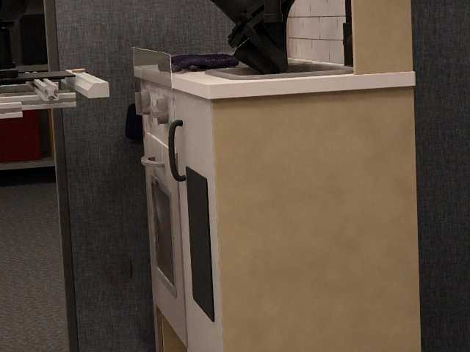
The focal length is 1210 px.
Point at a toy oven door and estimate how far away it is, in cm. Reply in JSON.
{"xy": [155, 160], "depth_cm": 205.1}
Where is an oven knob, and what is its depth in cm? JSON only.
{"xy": [161, 103], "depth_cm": 189.7}
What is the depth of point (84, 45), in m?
2.235
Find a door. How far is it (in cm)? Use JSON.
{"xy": [200, 193], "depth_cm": 167.1}
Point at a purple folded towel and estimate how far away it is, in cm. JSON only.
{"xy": [197, 59], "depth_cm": 185.5}
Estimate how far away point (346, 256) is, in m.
1.622
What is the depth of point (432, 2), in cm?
237.4
